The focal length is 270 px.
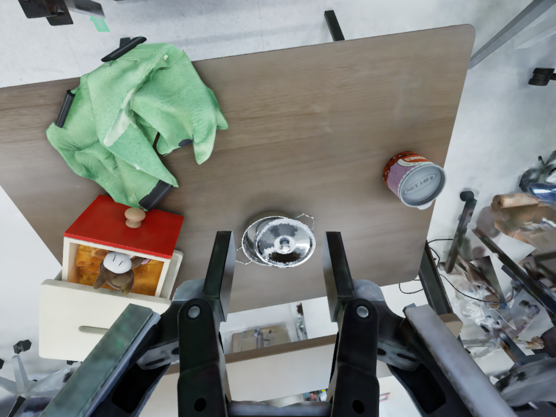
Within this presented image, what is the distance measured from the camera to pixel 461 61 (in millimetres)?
339

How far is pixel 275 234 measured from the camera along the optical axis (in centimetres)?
41.2

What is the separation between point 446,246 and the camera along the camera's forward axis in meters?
1.518

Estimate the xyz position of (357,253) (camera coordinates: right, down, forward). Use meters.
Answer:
(0.148, 0.084, 0.496)

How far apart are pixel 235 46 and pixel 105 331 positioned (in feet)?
2.954

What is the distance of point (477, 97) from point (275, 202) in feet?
3.771

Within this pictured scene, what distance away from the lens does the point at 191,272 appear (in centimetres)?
47.2

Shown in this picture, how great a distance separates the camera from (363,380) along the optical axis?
7.5cm

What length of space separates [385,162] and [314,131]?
0.124 metres

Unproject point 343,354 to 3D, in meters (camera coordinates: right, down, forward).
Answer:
(0.021, 0.046, 0.084)

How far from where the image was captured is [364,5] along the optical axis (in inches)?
34.70

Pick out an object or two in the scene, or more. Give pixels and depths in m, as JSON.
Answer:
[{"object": "green towel", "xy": [108, 126], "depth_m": 0.277}, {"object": "wooden box", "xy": [113, 228], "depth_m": 0.323}, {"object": "silver pot lid", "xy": [274, 237], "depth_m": 0.414}]

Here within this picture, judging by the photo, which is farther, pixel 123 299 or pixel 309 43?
pixel 309 43

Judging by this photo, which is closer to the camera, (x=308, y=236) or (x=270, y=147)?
(x=270, y=147)

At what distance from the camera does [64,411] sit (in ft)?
0.228

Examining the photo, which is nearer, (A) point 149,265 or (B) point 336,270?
(B) point 336,270

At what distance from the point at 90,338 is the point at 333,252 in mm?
406

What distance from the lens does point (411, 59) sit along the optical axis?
1.086 ft
